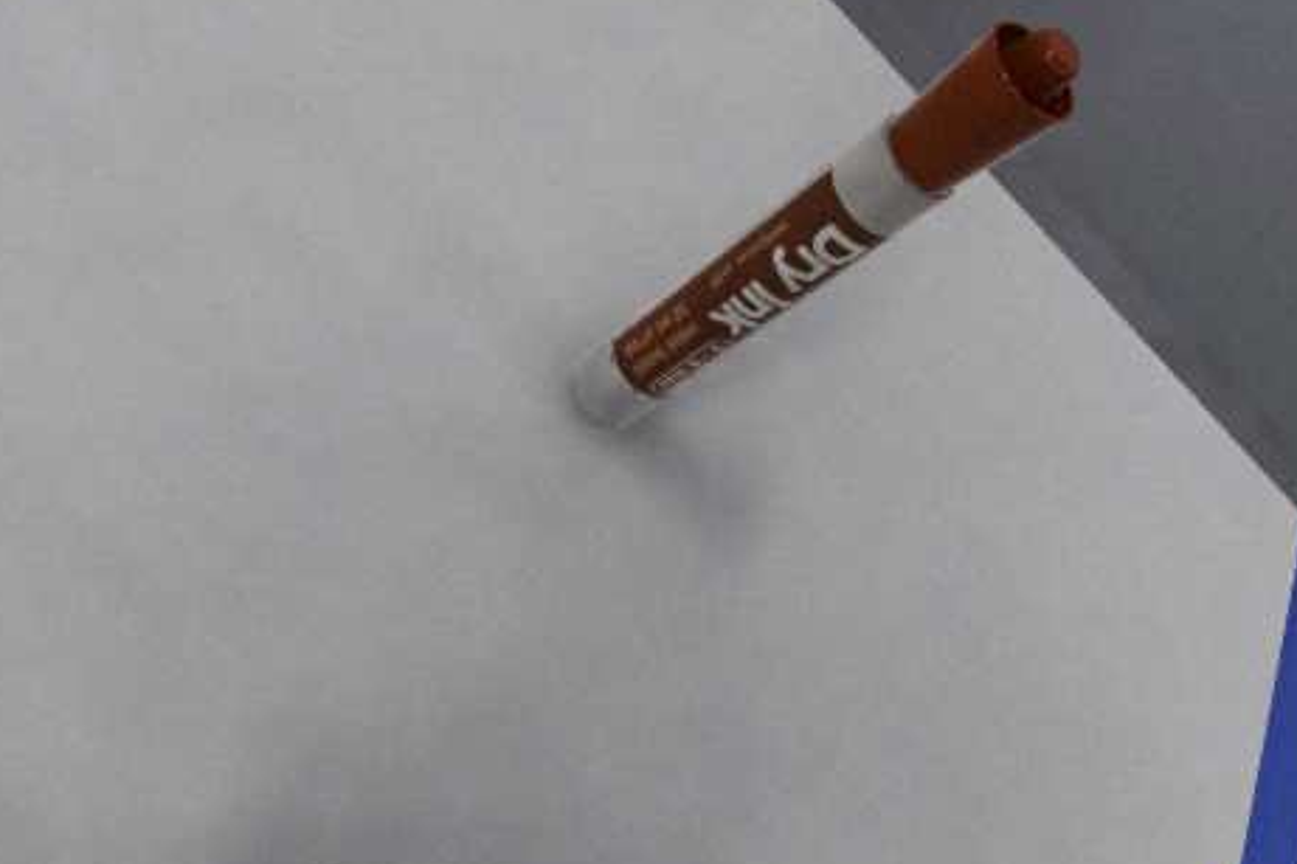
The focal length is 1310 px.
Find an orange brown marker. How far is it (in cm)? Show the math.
Location: (699, 322)
Endpoints: (726, 245), (778, 317)
Size in the image = sqrt((778 - 726)**2 + (317 - 245)**2) = 89 px
True size ~ 1.7 cm
Depth = focal length * true size / size in the image = 1310 * 1.7 / 89 = 25.0 cm
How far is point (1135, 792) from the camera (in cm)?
33.7
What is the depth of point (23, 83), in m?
0.246
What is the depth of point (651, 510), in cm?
28.7
